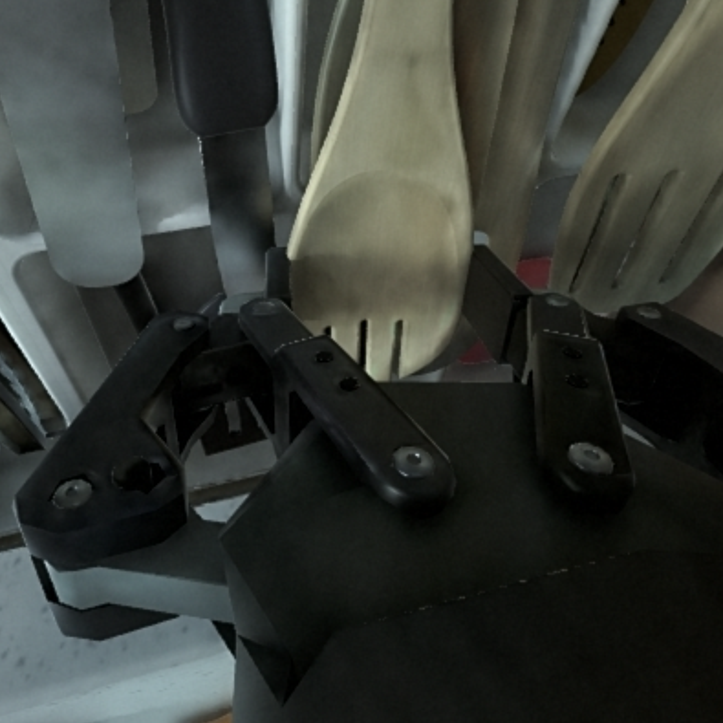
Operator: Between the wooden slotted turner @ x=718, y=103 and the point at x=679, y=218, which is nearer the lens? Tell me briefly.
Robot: That would be the wooden slotted turner @ x=718, y=103.
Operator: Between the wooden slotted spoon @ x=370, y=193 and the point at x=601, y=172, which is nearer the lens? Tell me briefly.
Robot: That would be the wooden slotted spoon @ x=370, y=193.
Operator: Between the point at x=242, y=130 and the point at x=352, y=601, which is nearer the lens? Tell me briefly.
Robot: That would be the point at x=352, y=601.
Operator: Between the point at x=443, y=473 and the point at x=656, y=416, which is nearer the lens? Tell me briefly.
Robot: That would be the point at x=443, y=473.
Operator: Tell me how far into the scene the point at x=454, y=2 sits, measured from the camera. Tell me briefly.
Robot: 12.3 centimeters or so.
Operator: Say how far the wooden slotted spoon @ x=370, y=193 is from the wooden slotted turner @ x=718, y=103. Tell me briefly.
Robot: Estimated: 10.0 centimeters.
